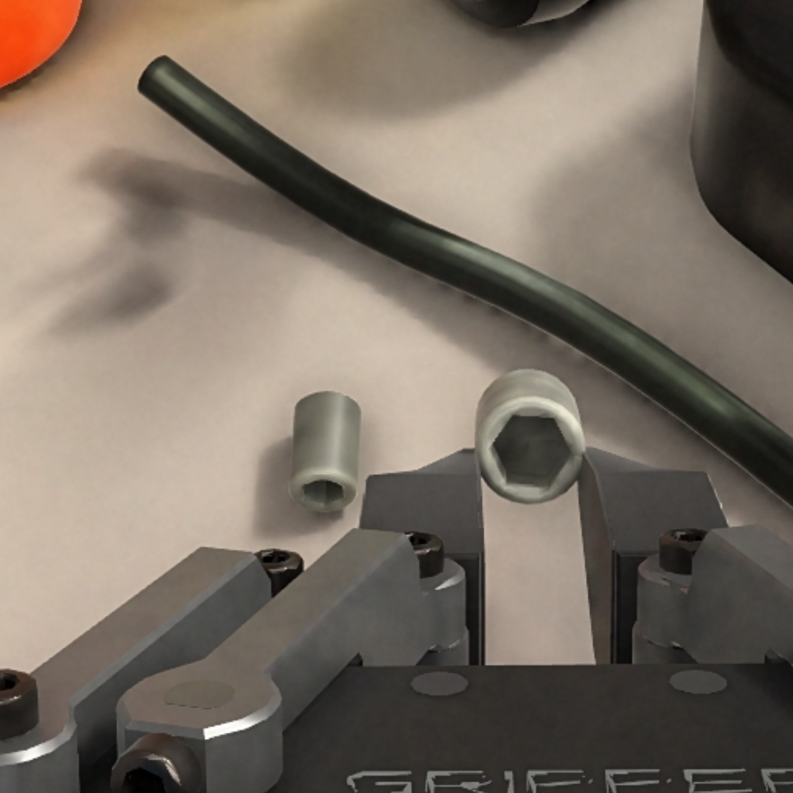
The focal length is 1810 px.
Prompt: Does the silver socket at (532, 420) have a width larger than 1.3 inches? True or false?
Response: false

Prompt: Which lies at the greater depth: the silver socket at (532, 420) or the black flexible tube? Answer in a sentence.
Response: Seen from the camera, of the silver socket at (532, 420) and the black flexible tube the further one is the black flexible tube.

